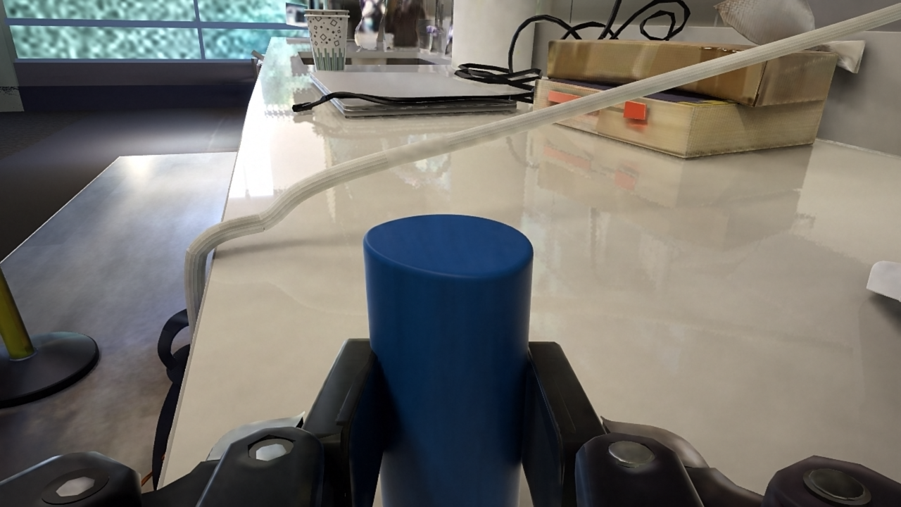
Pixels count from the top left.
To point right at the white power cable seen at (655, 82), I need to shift 5 inches right and 3 inches up.
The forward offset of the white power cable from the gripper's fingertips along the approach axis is 10 inches.
